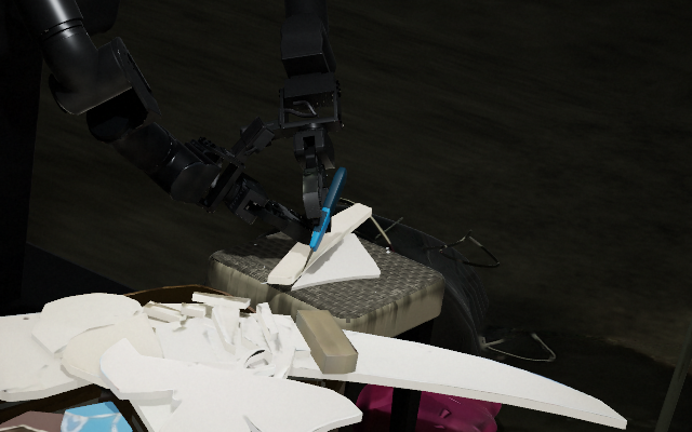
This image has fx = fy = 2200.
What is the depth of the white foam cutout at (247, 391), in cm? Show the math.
True span ≈ 35.3 cm
Edges: (104, 382), (348, 399)
Span in pixels = √((348 - 104)² + (399 - 382)²) = 245 px
Distance from the camera = focal length · true span / span in pixels = 2200 · 35.3 / 245 = 317.0 cm
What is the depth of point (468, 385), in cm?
338.4
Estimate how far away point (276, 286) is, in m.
3.640
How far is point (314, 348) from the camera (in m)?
3.376
